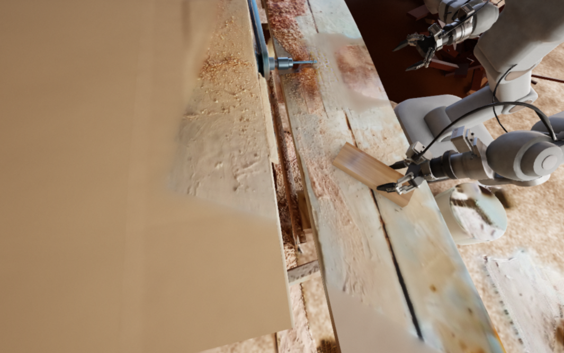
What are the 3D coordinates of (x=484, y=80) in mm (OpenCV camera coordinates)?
(1716, -809, 1783)

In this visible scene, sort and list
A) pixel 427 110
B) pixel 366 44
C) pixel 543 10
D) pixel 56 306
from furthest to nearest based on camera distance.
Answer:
pixel 366 44 → pixel 427 110 → pixel 543 10 → pixel 56 306

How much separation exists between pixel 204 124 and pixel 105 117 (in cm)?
25.9

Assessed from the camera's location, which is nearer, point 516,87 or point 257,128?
point 257,128

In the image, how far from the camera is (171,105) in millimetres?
650

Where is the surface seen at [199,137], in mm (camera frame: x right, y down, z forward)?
(-218, -106, 618)

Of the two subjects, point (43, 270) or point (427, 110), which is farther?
point (427, 110)

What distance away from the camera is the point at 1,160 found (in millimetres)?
574

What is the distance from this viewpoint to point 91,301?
47.9 cm

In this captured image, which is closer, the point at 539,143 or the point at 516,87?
the point at 539,143

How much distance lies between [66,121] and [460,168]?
0.97 m

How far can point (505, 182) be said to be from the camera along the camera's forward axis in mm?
439

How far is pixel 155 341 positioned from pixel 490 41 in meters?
1.44

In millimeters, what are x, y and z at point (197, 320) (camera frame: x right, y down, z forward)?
(-166, 288, 469)

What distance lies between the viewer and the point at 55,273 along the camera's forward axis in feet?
1.62

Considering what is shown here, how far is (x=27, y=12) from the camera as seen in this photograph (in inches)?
29.87

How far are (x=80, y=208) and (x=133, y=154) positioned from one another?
0.16 meters

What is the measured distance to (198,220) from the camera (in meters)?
0.54

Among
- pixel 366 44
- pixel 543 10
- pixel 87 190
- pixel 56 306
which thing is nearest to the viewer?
pixel 56 306

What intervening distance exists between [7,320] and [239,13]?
0.99 metres

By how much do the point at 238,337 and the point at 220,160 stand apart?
0.39 meters

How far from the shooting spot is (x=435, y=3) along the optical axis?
0.94 metres

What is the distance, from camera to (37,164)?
0.57 metres
